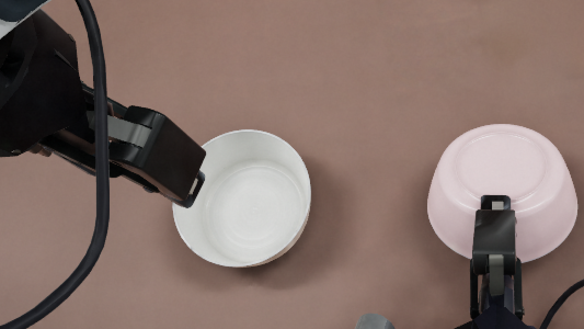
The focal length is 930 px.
The range from the camera to the spot at pixel (88, 257) is 40.2 cm.
The range from the camera to the white bowl at pixel (261, 215) is 81.5 cm.
The range from the camera to the spot at pixel (37, 158) is 89.0 cm.
The range from the camera to the spot at pixel (183, 64) is 88.8 cm.
The range from the camera to the spot at pixel (304, 133) is 83.6 cm.
The range from the camera to the spot at pixel (346, 33) is 85.9 cm.
From the lens, the spot at pixel (226, 139) is about 80.4 cm away.
Seen from the camera, the spot at pixel (195, 54) lies at a depth of 88.8 cm.
